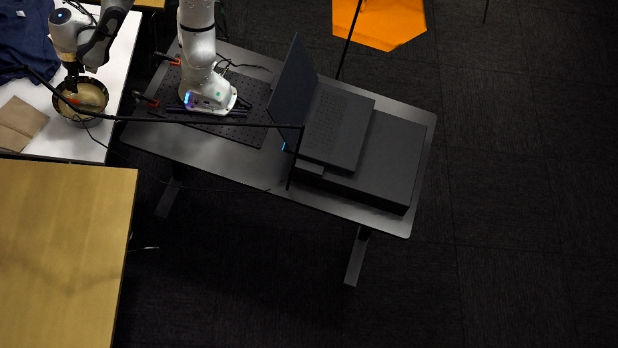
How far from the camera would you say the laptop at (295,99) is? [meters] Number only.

2.18

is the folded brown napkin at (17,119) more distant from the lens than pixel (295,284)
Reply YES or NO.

NO

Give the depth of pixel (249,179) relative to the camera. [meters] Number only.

2.26

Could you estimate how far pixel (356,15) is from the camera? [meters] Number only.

2.21

